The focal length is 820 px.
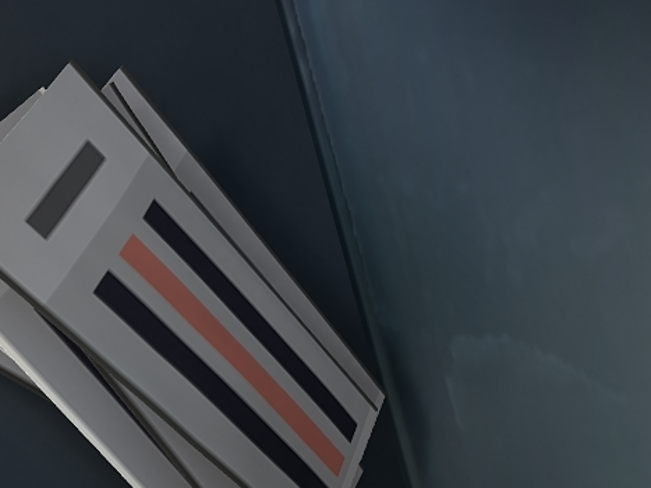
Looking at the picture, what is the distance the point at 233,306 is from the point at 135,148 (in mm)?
60

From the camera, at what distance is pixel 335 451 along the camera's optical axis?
307 mm

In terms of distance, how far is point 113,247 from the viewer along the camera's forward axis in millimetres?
237

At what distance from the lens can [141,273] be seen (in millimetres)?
243

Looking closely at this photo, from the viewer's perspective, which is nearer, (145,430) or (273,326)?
(145,430)

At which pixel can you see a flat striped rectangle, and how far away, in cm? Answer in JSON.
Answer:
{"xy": [250, 414], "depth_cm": 27.1}

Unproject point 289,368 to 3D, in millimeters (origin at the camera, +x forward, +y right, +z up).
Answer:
(290, -13, -44)

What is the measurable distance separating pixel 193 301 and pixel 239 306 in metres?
0.021

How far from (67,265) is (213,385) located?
63 mm

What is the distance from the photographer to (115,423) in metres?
0.253

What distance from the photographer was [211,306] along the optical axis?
0.263 metres

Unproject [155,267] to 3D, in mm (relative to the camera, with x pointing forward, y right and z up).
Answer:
(247, -51, -7)

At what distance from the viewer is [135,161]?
249 millimetres

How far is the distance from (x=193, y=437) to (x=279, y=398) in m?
0.039

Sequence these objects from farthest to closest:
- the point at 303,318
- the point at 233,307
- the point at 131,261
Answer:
the point at 303,318 → the point at 233,307 → the point at 131,261

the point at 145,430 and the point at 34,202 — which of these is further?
the point at 145,430

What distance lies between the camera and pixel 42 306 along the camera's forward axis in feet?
0.717

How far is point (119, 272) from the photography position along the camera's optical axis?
23.7 cm
